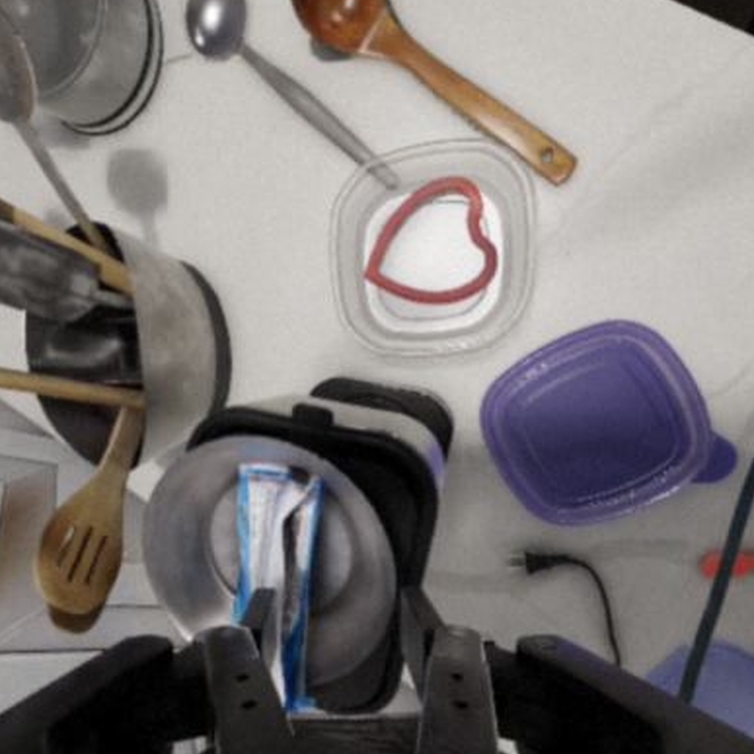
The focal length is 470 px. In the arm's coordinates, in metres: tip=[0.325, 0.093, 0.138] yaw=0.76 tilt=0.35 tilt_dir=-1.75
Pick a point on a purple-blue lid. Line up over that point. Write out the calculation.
Purple-blue lid: pixel (565, 474)
Going straight down, the gripper lands at: (371, 539)
Error right in the image ≈ 0.134 m
Error up in the image ≈ -0.036 m (measured parallel to the ground, though from here the point appears above the landing spot)
Image right, in the arm's axes = (cos(yaw), sin(yaw)) = (cos(0.76), sin(0.76)) = (0.725, 0.689)
Image up, in the arm's axes = (-sin(yaw), cos(yaw)) = (-0.689, 0.725)
Move = error right × image right + error up × image up = 0.134 × (0.725, 0.689) + (-0.036) × (-0.689, 0.725) = (0.122, 0.066) m
Goal = tip + move = (0.325, 0.093) + (0.122, 0.066) = (0.447, 0.159) m
Distance to move = √(0.122² + 0.066²) = 0.139 m
Lined up before moving (within 0.02 m)? 0.139 ≥ 0.02, so no
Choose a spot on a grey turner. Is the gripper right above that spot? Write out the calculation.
Grey turner: pixel (24, 285)
Going straight down, the gripper lands at: (371, 539)
Error right in the image ≈ -0.305 m
Error up in the image ≈ 0.129 m
Image right, in the arm's axes = (cos(yaw), sin(yaw)) = (cos(0.76), sin(0.76)) = (0.725, 0.689)
Image up, in the arm's axes = (-sin(yaw), cos(yaw)) = (-0.689, 0.725)
Move = error right × image right + error up × image up = -0.305 × (0.725, 0.689) + 0.129 × (-0.689, 0.725) = (-0.310, -0.117) m
Goal = tip + move = (0.325, 0.093) + (-0.310, -0.117) = (0.015, -0.024) m
Distance to move = √((-0.310)² + (-0.117)²) = 0.331 m
Lined up (within 0.02 m)? 0.331 ≥ 0.02, so no
